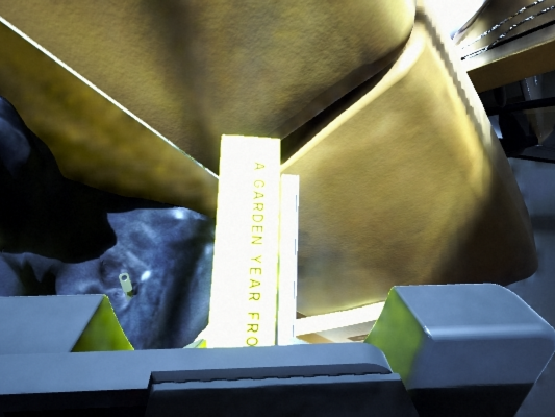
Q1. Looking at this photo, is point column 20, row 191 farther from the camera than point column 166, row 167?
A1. No.

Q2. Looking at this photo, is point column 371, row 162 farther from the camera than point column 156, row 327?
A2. Yes.

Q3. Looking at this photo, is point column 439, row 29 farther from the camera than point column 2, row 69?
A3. Yes.

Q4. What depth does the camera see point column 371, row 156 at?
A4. 14.3 in.

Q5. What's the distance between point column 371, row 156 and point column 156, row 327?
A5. 11.3 in.

